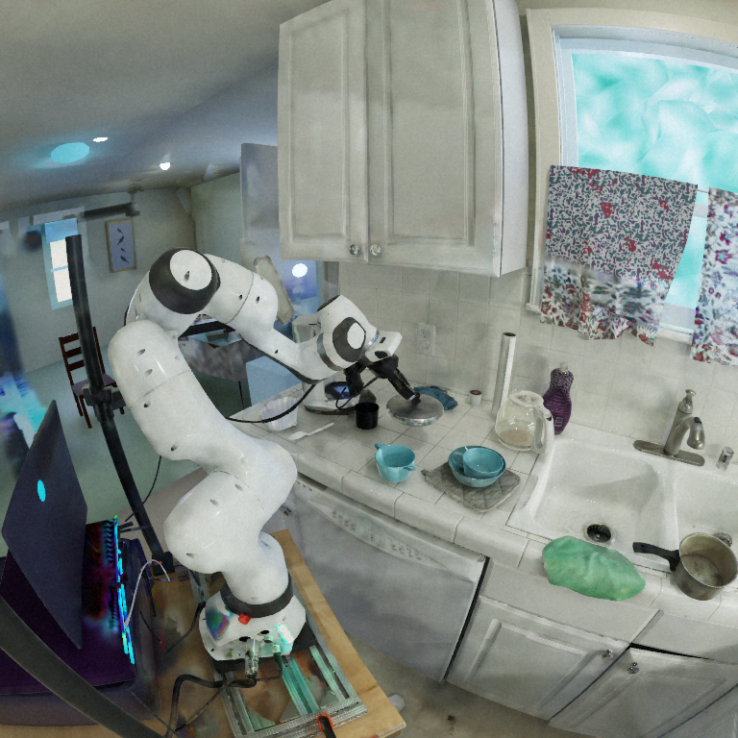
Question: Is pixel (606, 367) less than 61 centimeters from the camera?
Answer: No.

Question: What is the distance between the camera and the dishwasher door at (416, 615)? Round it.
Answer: About 92 centimeters.

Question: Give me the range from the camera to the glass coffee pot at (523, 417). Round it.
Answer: About 95 centimeters.

